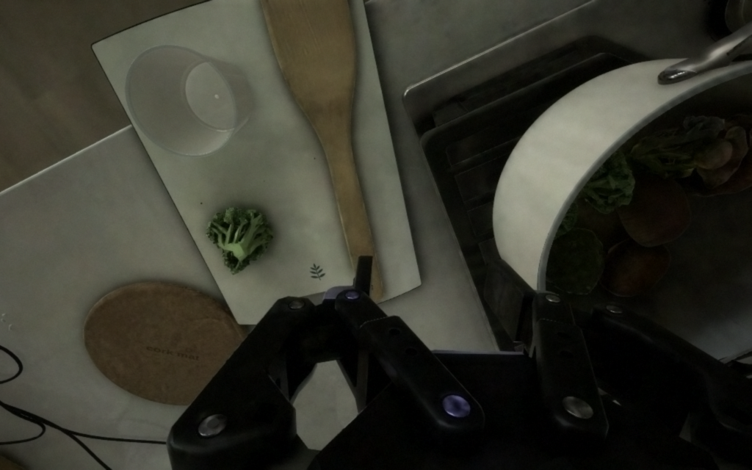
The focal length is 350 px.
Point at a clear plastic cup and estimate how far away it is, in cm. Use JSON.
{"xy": [211, 91], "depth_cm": 28.3}
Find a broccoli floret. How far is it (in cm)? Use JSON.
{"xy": [250, 245], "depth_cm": 32.0}
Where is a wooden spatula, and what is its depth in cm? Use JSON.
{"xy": [315, 53], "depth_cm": 27.2}
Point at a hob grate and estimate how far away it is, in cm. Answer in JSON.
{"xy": [493, 113], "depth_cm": 26.7}
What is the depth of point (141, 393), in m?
0.43
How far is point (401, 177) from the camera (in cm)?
33.5
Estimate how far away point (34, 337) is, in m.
0.40
